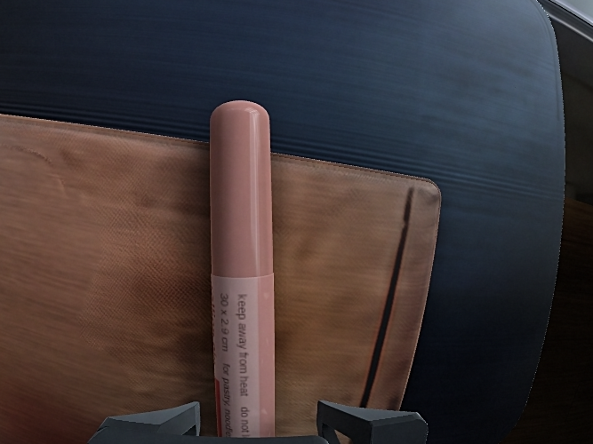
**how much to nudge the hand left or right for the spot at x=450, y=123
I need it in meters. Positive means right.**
0.125

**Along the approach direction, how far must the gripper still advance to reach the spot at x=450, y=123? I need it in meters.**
0.042

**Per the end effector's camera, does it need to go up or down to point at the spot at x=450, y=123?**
up

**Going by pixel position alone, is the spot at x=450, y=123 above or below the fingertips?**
above

